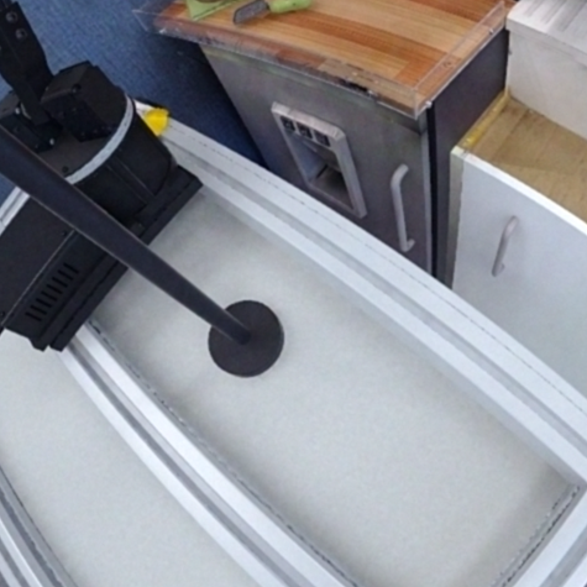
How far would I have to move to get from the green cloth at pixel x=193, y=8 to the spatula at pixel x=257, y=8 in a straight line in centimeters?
Around 10.7cm.
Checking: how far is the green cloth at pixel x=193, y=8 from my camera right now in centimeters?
Around 48.7cm.
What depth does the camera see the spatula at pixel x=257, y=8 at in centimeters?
Around 43.6cm.
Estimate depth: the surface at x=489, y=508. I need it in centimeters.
Around 26.1cm.
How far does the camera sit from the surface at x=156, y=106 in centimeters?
Around 44.8cm.
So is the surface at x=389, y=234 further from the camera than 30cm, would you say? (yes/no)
Yes.
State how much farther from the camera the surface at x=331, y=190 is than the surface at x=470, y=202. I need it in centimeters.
Around 17.7cm.
